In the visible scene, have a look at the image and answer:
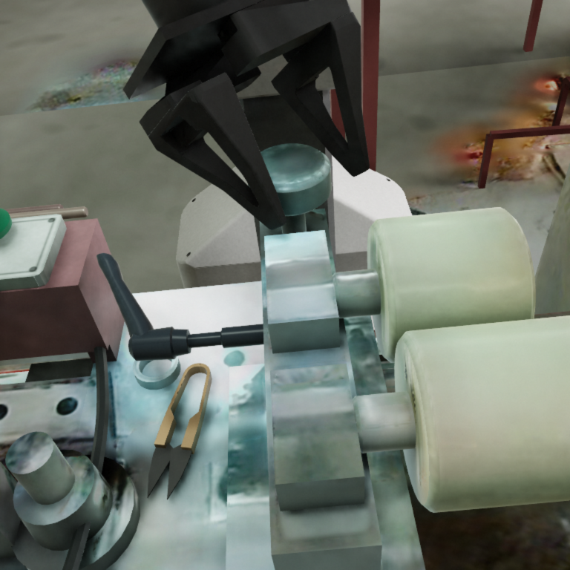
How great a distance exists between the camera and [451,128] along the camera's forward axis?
2.10 metres

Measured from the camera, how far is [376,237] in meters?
0.26

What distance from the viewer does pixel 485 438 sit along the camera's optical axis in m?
0.19

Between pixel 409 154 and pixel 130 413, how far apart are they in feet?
5.79

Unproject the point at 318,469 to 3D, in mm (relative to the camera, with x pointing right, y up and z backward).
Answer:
(12, -66, -210)

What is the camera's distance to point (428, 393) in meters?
0.20

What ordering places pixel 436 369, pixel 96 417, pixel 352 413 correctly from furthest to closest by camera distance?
pixel 96 417
pixel 352 413
pixel 436 369

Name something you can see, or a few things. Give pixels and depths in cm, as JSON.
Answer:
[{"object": "snips", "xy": [176, 459], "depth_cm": 37.1}, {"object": "small tape roll", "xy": [166, 378], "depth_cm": 41.4}]

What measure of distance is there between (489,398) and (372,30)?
105.0cm

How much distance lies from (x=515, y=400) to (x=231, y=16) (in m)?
0.20

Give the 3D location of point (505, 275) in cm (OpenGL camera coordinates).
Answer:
(9.2, 0.4, -24.5)

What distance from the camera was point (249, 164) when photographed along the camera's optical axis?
0.903 feet

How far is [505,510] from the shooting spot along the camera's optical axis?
1.401 feet

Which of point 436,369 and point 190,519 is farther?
point 190,519

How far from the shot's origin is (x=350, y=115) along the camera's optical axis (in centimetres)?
31.5

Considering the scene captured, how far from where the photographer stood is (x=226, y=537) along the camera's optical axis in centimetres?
32.7

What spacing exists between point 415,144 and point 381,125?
17.9 centimetres

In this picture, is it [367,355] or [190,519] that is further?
[367,355]
